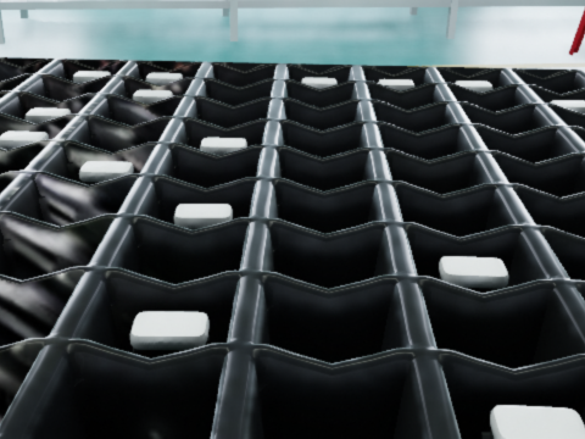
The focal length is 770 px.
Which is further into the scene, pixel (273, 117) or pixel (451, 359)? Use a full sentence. Comparing how far pixel (273, 117) and pixel (451, 359) are from the camera, the farther is pixel (273, 117).
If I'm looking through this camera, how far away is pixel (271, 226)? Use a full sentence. Pixel (271, 226) is at a depth of 0.216 metres.
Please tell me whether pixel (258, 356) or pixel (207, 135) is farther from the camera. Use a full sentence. Comparing pixel (207, 135) and pixel (258, 356), the more distant object is pixel (207, 135).
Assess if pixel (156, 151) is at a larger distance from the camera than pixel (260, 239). Yes.
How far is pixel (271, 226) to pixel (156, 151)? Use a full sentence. Pixel (156, 151) lies at a distance from pixel (271, 226) of about 0.070 metres.
